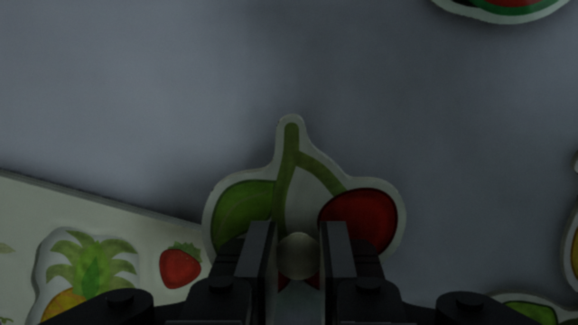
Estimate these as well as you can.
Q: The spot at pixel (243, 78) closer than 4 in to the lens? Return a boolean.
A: False
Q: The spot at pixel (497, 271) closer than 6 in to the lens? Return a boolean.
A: False
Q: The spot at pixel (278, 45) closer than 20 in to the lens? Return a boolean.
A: True
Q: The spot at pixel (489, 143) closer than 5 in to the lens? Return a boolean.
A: False
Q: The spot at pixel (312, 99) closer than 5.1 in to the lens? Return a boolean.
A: False
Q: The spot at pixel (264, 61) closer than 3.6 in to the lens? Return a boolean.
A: False
